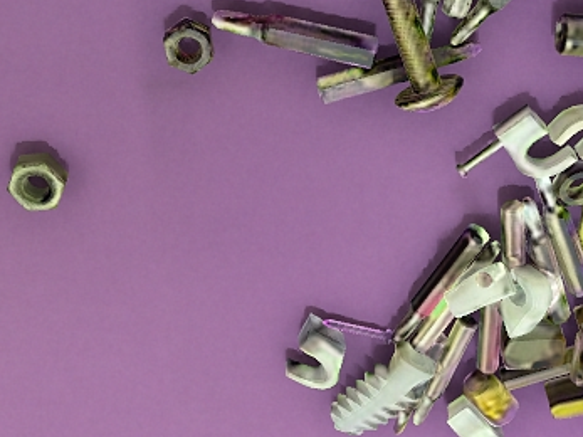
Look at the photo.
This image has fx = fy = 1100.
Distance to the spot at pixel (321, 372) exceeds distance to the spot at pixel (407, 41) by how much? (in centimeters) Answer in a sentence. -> The spot at pixel (321, 372) sits 4.7 centimetres further back.
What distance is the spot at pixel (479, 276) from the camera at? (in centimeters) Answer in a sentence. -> I'd estimate 20.1 centimetres.
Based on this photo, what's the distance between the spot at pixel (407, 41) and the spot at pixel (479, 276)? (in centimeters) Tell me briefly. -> About 4.6 centimetres.
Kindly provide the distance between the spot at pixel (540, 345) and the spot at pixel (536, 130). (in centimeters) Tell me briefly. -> Estimated: 4.8 centimetres.
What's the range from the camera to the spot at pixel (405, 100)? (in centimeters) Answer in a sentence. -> The spot at pixel (405, 100) sits about 19.0 centimetres away.
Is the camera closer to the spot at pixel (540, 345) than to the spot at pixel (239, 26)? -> No.
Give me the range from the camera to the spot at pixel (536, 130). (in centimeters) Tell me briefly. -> Around 19.9 centimetres.
